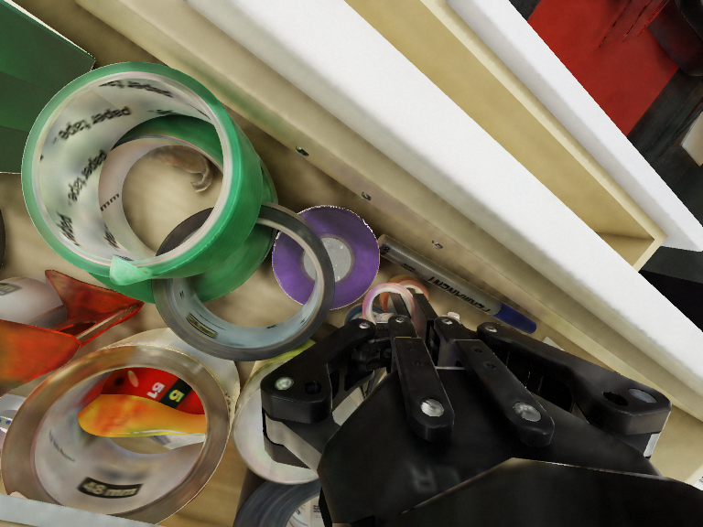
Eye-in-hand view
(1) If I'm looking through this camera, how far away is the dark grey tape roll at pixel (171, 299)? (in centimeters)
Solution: The dark grey tape roll at pixel (171, 299) has a depth from the camera of 13.3 centimeters.
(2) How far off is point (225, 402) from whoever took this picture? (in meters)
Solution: Measured from the camera, point (225, 402) is 0.151 meters away.
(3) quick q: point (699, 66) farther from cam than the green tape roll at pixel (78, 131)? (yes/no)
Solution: yes
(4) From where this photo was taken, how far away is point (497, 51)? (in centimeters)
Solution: The distance from the camera to point (497, 51) is 21.7 centimeters.
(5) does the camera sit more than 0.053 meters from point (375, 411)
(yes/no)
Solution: yes
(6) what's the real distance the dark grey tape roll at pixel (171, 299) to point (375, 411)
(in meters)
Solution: From the dark grey tape roll at pixel (171, 299) to point (375, 411) it is 0.120 meters.
